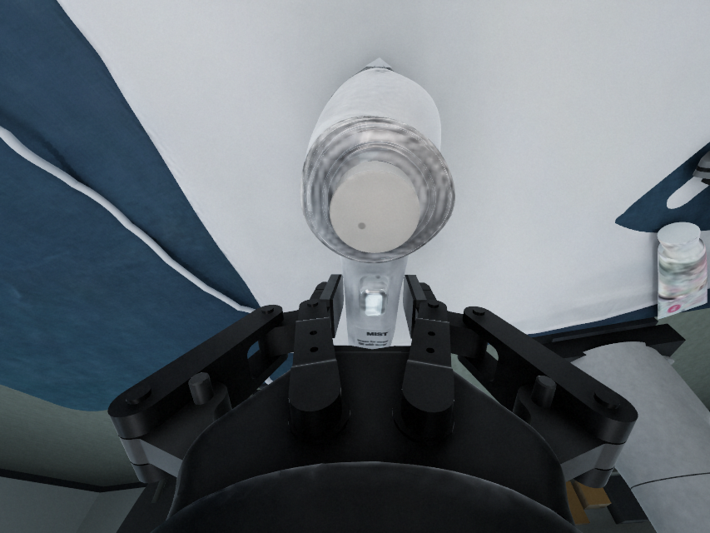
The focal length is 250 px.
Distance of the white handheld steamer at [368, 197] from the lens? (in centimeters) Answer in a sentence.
Looking through the camera, the white handheld steamer at [368, 197] is about 7.7cm away.

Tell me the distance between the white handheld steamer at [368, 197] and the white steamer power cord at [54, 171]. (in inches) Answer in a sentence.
Measured in 3D, the distance from the white handheld steamer at [368, 197] to the white steamer power cord at [54, 171] is 10.6in.

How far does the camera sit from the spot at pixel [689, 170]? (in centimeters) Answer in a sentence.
The depth of the spot at pixel [689, 170] is 19.2cm.

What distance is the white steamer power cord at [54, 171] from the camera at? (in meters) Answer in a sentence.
Seen from the camera, the white steamer power cord at [54, 171] lies at a depth of 0.210m.

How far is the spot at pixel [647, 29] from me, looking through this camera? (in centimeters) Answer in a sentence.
The spot at pixel [647, 29] has a depth from the camera of 14.1cm.

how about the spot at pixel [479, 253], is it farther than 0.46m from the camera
no

